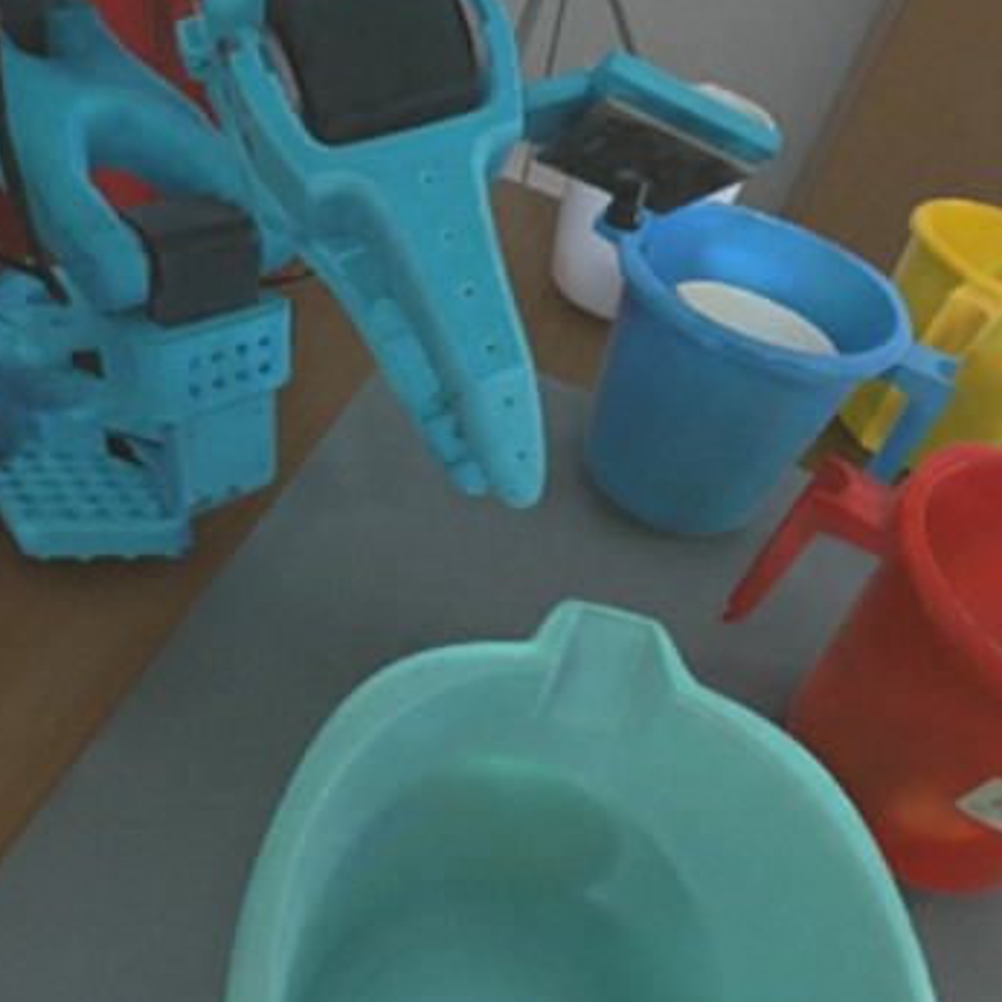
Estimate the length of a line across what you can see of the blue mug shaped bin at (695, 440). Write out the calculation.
Actual span ≈ 14.0 cm
Opposite edges: (601, 363), (949, 377)
Apparent span = √((949 − 601)² + (377 − 363)²) = 348 px
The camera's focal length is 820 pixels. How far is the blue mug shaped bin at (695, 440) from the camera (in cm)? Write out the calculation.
Distance from the camera = focal length × actual span ÷ apparent span = 820 × 14.0 ÷ 348 = 33.0 cm
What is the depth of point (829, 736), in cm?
28.5
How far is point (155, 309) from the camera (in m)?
0.237
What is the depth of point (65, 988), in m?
0.219
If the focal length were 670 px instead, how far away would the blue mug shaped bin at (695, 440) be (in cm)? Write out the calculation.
Distance from the camera = focal length × actual span ÷ apparent span = 670 × 14.0 ÷ 348 = 27.0 cm
